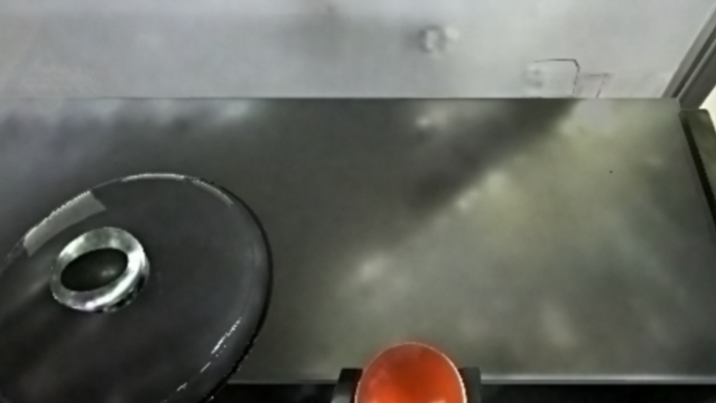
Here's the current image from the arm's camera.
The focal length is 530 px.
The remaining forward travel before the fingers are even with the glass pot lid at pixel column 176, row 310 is 4.4 cm.
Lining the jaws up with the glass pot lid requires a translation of 9.5 cm left and 0.9 cm up.
